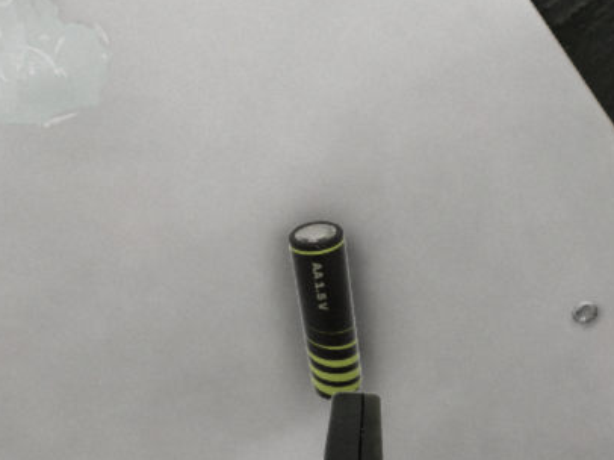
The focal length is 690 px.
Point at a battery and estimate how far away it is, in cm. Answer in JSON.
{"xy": [328, 285], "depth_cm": 17.5}
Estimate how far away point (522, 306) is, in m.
0.193
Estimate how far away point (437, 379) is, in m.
0.206
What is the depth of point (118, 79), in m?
0.164
